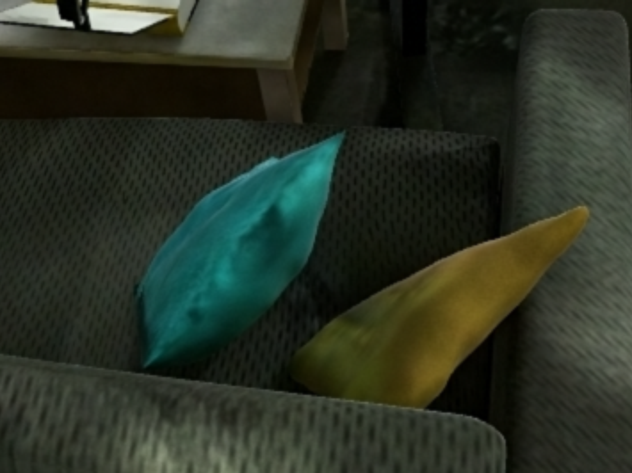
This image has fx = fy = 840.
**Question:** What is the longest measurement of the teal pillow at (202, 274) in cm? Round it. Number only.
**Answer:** 28

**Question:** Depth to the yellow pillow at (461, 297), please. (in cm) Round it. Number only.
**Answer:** 72

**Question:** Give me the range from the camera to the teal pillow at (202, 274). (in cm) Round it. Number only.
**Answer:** 80

